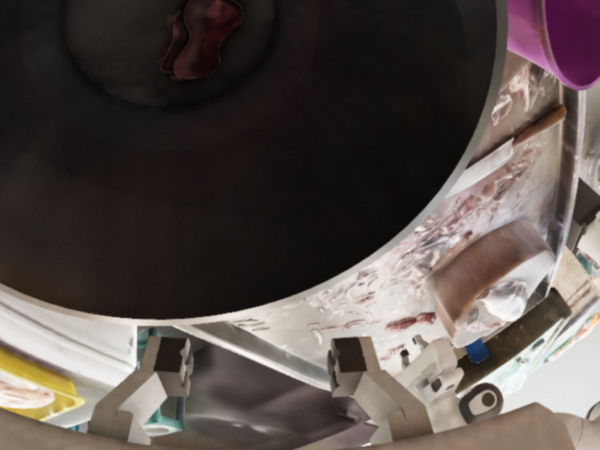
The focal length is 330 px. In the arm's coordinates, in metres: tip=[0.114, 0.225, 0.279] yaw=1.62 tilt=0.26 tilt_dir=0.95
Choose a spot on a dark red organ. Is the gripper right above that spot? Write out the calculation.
Dark red organ: pixel (198, 52)
Going straight down, the gripper lands at: (209, 115)
Offset right in the picture ≈ -0.006 m
Offset up in the picture ≈ 0.059 m
Picture right, in the arm's axes = (cos(yaw), sin(yaw)) = (cos(1.62), sin(1.62)) = (-0.049, 0.999)
Picture up, in the arm's axes = (-sin(yaw), cos(yaw)) = (-0.999, -0.049)
Move = offset right × picture right + offset up × picture up = -0.006 × (-0.049, 0.999) + 0.059 × (-0.999, -0.049) = (-0.059, -0.009) m
Goal = tip + move = (0.114, 0.225) + (-0.059, -0.009) = (0.055, 0.216) m
Length of the move = √((-0.059)² + (-0.009)²) = 0.060 m
Lined up (within 0.02 m)? 0.060 ≥ 0.02, so no
